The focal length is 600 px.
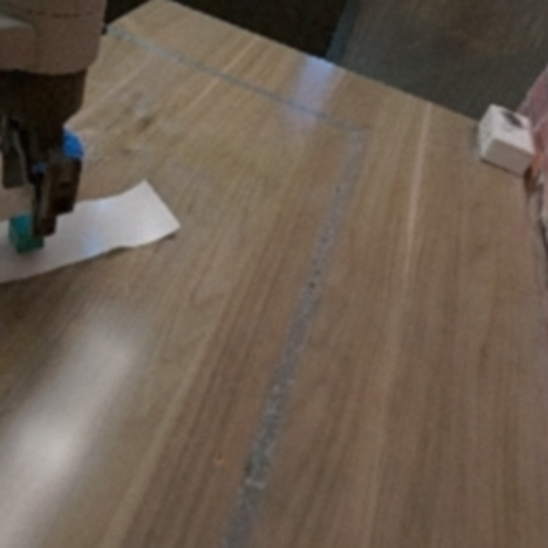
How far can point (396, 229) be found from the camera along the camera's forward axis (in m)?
0.787

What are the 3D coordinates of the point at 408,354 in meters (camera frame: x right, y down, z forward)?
(0.134, 0.076, 0.639)

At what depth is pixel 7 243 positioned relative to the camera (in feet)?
1.878

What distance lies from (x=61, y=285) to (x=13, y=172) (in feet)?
0.379

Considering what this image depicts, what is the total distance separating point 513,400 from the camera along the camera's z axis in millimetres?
640

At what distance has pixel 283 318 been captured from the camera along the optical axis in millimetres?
619

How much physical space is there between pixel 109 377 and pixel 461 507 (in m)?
0.306

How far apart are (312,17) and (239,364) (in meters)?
1.917

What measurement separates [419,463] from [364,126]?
1.876 feet

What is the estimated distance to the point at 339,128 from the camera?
0.934 meters

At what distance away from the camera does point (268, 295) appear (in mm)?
634

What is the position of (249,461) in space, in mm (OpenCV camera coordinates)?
(-21, 143, 504)

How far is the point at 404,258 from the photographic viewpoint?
74.9 centimetres

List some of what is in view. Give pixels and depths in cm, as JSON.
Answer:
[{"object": "white box", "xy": [517, 151], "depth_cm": 96.5}]

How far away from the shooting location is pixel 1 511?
16.57 inches

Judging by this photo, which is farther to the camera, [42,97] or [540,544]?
[540,544]
